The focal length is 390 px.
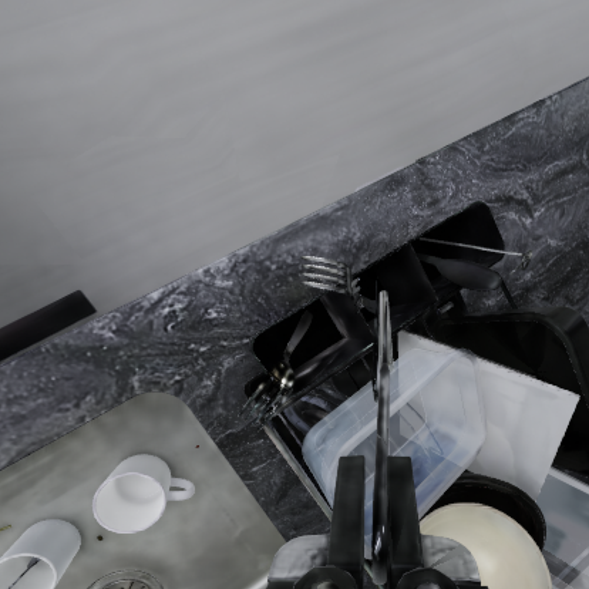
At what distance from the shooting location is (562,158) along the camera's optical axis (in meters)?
0.57

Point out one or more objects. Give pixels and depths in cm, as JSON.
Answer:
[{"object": "white mug", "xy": [130, 485], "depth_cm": 56.0}]

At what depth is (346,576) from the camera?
59mm

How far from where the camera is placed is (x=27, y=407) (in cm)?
43.2

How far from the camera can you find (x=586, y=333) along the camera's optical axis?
0.28 meters

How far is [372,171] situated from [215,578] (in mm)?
1301

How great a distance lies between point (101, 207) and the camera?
1.30 metres

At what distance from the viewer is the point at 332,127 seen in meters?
1.44

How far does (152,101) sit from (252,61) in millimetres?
322

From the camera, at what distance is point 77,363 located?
1.455 ft

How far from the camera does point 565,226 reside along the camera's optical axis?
0.56 meters

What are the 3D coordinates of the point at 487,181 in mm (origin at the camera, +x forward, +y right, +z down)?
(546, 282, -148)

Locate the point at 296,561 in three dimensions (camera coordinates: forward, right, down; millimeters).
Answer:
(69, 1, 55)
